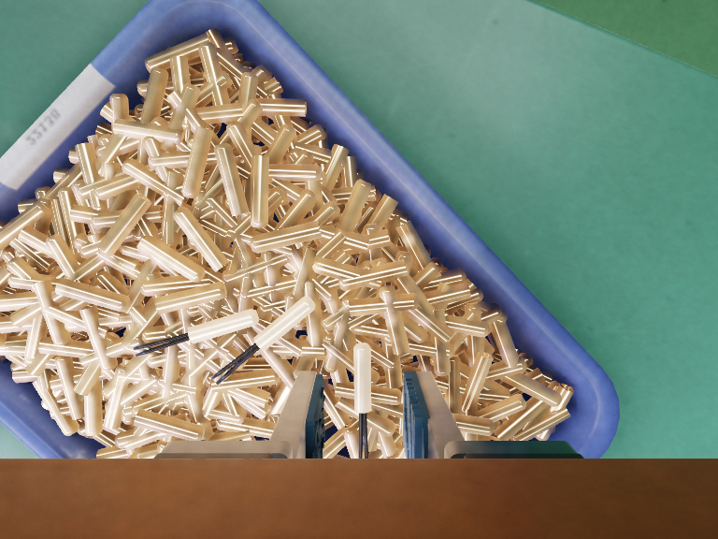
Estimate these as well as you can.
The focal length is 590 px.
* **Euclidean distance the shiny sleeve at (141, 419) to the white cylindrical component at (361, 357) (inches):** 3.0
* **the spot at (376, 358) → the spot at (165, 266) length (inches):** 3.1
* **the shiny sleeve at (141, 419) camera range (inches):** 7.9
